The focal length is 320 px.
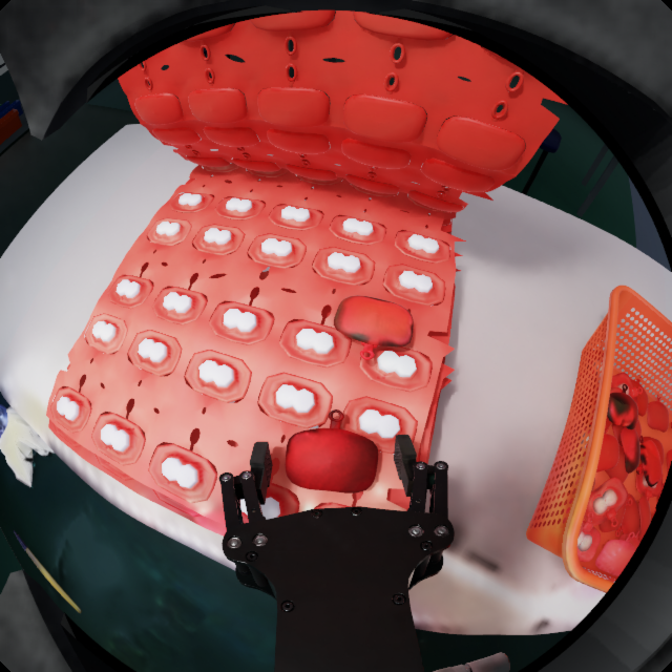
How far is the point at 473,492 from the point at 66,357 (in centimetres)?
44.4

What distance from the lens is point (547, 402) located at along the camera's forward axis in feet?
0.883

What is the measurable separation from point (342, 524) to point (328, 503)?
0.076 meters

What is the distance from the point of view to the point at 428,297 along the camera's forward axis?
237 millimetres

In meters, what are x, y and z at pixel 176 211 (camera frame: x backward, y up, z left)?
(-0.277, 0.123, 0.158)

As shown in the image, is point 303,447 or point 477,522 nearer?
point 303,447

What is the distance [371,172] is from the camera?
0.236 m

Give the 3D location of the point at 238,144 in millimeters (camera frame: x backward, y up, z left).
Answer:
(-220, 154, 78)

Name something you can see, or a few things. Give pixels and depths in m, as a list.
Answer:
- white sheet (126, 158): 0.452 m
- orange basket (569, 530): 0.136 m
- white crumpled tissue (15, 439): 0.228 m

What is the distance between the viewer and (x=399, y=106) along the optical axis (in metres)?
0.143

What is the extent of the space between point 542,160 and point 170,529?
5.600 ft

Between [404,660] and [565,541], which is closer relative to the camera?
[404,660]

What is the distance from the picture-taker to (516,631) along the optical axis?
0.561 ft

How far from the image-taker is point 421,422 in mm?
195

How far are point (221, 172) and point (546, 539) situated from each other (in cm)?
45.6

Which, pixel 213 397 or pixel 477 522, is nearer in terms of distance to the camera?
pixel 213 397

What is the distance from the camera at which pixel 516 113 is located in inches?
4.79

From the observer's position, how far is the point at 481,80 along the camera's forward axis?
0.114m
